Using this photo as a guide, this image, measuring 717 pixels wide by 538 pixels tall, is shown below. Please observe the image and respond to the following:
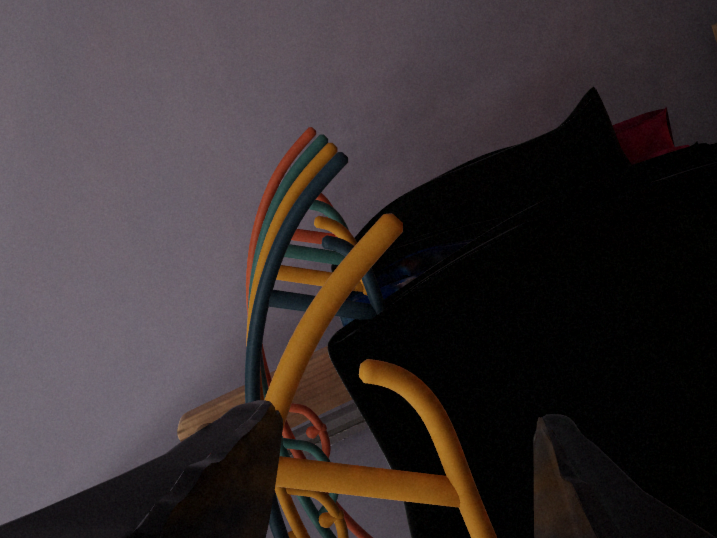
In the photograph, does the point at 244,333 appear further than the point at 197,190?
Yes

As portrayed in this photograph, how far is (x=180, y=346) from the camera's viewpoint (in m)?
0.756

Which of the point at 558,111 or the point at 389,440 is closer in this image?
the point at 389,440

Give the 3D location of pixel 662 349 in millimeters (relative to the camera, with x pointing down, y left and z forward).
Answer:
(36, -136, 384)

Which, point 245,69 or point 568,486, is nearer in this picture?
point 568,486

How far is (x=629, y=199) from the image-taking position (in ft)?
1.300

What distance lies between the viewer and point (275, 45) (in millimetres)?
642

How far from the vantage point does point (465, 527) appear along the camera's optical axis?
1.390 ft

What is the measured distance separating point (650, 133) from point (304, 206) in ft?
0.984

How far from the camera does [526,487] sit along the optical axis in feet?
1.346

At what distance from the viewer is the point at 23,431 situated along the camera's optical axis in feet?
2.484

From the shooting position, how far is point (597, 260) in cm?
39.0

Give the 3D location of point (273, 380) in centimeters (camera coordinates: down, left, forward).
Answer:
(2.9, 2.2, 22.3)

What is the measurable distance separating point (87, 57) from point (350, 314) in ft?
1.078

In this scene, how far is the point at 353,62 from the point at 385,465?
0.381 meters

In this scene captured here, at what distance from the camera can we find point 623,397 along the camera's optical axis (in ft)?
1.279

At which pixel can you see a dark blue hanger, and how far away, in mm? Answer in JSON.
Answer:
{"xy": [310, 191], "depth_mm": 387}

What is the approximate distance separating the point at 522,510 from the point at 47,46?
442mm
